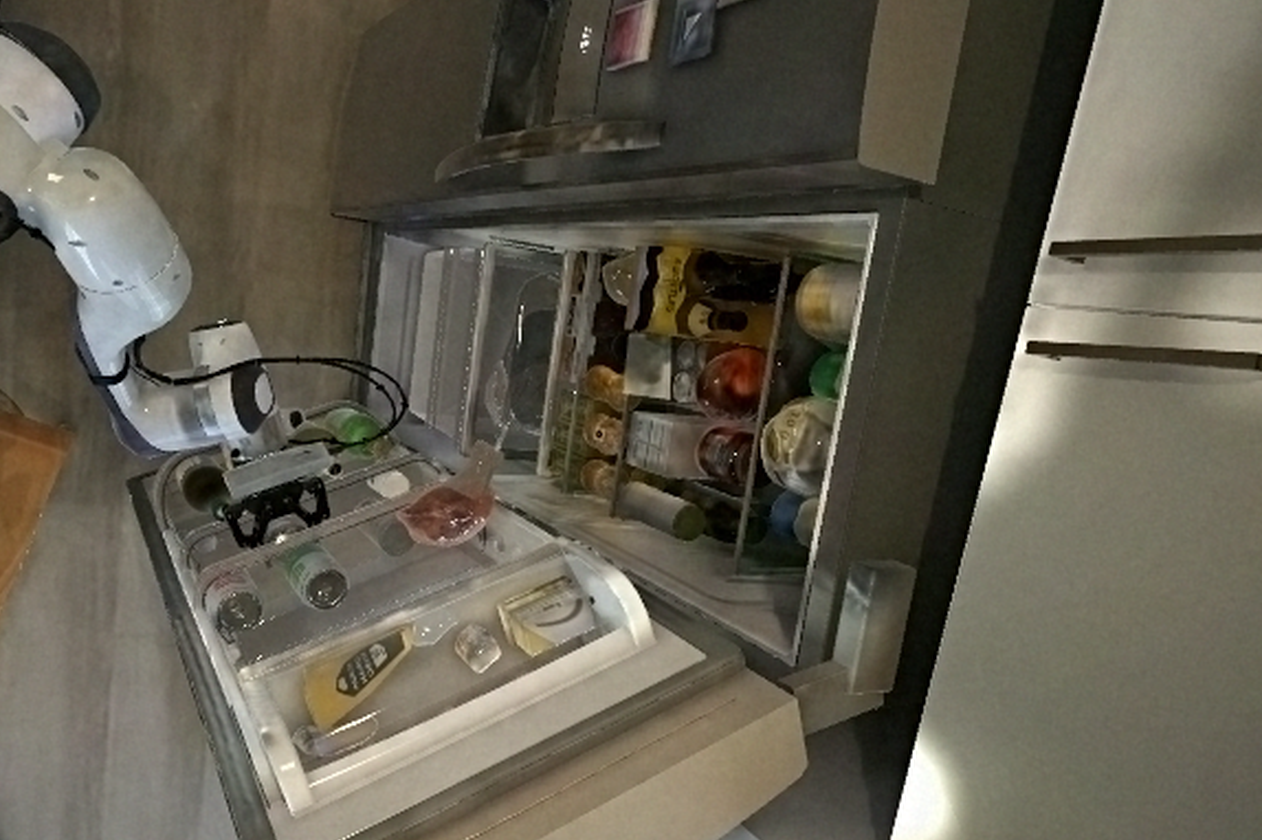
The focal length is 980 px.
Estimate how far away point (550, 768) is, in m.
0.877
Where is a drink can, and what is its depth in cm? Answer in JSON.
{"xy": [238, 594], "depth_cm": 122.2}
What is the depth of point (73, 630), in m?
2.253
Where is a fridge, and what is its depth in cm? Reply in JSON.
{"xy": [489, 78], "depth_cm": 146.5}
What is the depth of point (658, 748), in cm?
87.5
